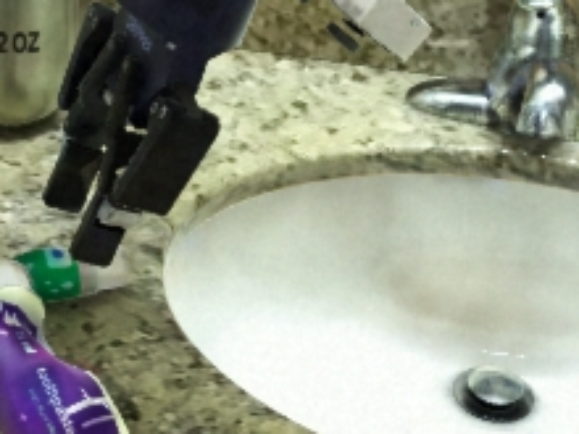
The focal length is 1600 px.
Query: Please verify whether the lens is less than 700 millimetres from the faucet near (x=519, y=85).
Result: No
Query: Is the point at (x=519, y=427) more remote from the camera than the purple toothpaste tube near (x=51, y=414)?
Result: Yes
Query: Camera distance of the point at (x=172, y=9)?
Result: The camera is 734 millimetres from the point at (x=172, y=9).
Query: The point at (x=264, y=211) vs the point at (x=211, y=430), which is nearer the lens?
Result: The point at (x=211, y=430), by the look of it.
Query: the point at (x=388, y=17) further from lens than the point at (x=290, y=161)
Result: No
